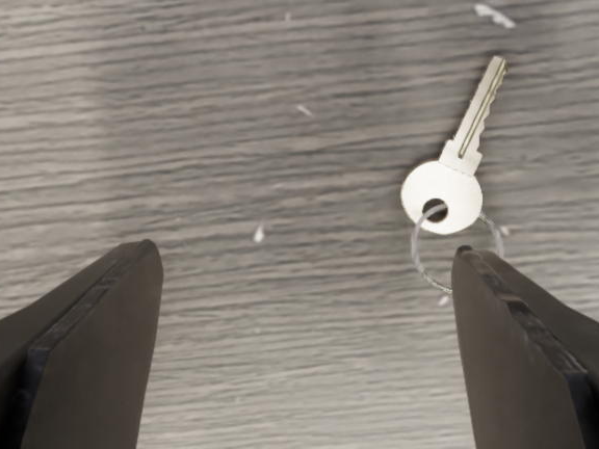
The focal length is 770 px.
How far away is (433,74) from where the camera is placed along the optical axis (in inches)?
7.04

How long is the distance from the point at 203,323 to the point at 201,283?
1.1 cm

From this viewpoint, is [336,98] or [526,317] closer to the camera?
[526,317]

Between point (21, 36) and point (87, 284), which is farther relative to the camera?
point (21, 36)

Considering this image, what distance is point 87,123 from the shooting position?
0.188m

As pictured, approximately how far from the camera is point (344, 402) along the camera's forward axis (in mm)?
204

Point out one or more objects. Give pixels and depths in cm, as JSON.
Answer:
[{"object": "silver key", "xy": [462, 156], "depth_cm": 18.1}]

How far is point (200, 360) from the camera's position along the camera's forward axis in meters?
0.204

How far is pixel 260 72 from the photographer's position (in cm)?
18.2

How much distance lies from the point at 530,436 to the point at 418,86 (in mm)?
100

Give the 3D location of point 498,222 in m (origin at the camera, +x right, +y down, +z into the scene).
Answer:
(0.049, 0.000, 0.188)

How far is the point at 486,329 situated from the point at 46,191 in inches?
4.70

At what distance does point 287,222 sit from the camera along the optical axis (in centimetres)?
19.2

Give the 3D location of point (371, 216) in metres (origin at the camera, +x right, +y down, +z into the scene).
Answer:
(0.018, -0.002, 0.190)

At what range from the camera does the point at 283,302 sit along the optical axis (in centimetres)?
19.8

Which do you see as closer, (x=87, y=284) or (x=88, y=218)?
(x=87, y=284)

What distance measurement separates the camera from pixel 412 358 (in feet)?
0.654

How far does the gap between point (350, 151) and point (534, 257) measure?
2.08 inches
